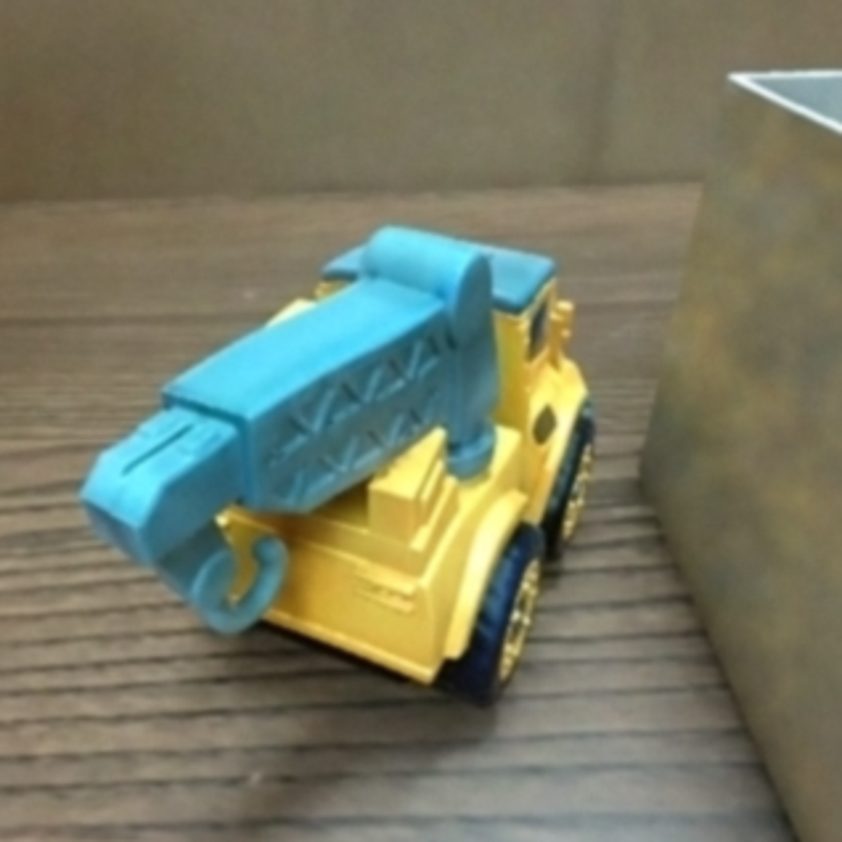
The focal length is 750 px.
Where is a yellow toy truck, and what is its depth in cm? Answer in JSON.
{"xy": [414, 491], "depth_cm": 9.9}
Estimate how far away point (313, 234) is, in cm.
36.2
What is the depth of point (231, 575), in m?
0.09
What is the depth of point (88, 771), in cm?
13.3
